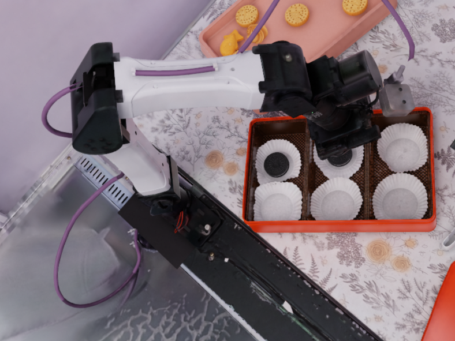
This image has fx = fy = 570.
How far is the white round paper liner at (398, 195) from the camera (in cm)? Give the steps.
Physical span ~ 8.9 cm
Edges: (372, 196), (427, 195)
Apparent span = sqrt((427 - 372)**2 + (196 - 195)**2) = 55 px
Distance from the camera = focal length * physical span / apparent span = 570 * 8.9 / 55 = 92.2 cm
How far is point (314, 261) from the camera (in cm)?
98.2
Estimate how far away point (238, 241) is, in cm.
103.4
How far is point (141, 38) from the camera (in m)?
1.219
